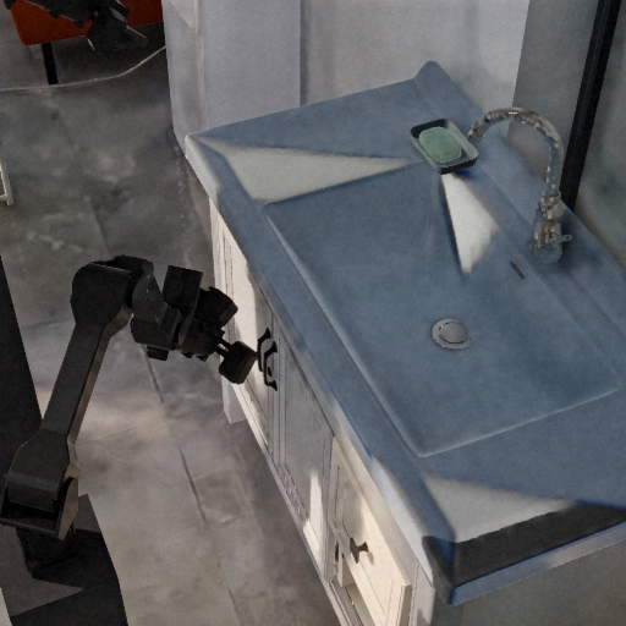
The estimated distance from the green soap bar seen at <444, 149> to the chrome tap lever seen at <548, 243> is 0.33m.
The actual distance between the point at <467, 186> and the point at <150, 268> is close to 0.68m.
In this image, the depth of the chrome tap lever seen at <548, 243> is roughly 1.80m.
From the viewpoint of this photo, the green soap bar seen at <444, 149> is 2.04m away.
